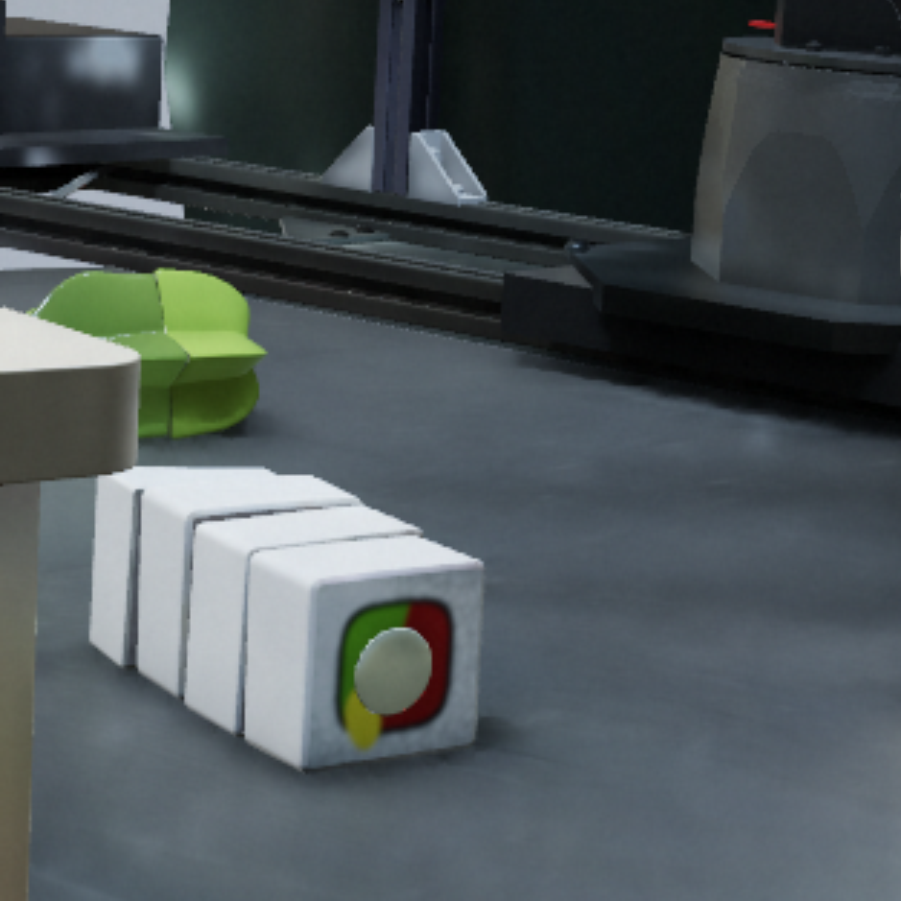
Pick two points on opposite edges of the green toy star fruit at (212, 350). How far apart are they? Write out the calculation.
Real size ~ 4.3 cm
Edges: (206, 274), (220, 431)
Size in the image = sqrt((220 - 206)**2 + (431 - 274)**2) = 158 px
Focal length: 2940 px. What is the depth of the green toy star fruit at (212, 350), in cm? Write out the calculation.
Depth = focal length * real size / size in the image = 2940 * 4.3 / 158 = 80.0 cm
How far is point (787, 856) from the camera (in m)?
0.494
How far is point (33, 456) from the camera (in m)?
0.284
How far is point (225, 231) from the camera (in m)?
1.074
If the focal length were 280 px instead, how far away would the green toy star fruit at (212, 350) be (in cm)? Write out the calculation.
Depth = focal length * real size / size in the image = 280 * 4.3 / 158 = 7.6 cm
